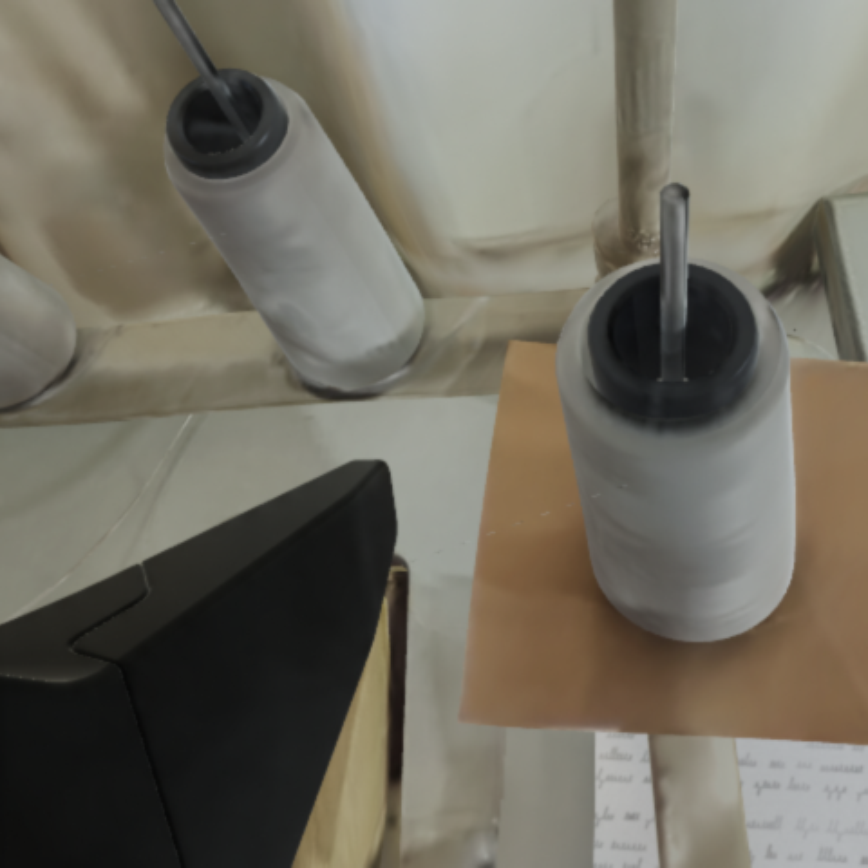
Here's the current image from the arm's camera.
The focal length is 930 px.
Is pixel x=317, y=235 left or right of the gripper, and by how much? left: 0.094m
Right or left: which way to slide the gripper toward pixel x=147, y=409? left
What is the remaining forward travel for the fingers to reach the thread cone at pixel x=695, y=436? 0.046m
Is the gripper pointing at the thread cone at pixel x=695, y=436 tightly enough, meaning within 0.03m? True or false? true
If the gripper moves 0.43m in the direction it points, is it still short of pixel x=257, y=358, or not? True or false? false
How far left/right must the TCP travel to sit in line with pixel x=257, y=358? left: 0.143m
